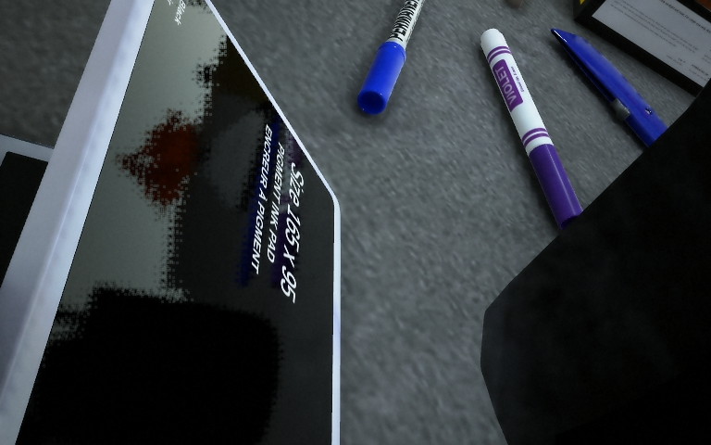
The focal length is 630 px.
(1) From the camera, how far is the spot at [129, 259]? (in millimeters)
Solution: roughly 106 mm
(2) Tell me the distance from the camera to the blue utility knife at [613, 89]. (in millimeters)
Solution: roughly 416 mm
(3) which is deeper the purple marker at [514, 101] or the spot at [275, 243]
Solution: the purple marker at [514, 101]
(4) Guess how far the blue marker at [409, 15] is from the lens. (in millimeters)
Solution: roughly 345 mm
(5) the depth at the spot at [52, 182]? (in millimeters)
Solution: roughly 101 mm
